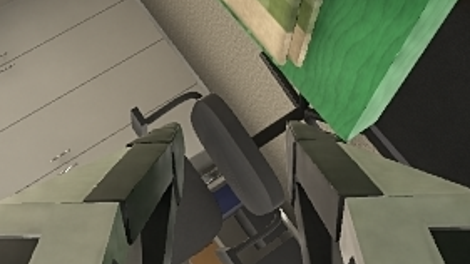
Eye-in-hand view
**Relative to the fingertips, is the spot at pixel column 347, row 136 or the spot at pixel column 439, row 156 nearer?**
the spot at pixel column 347, row 136

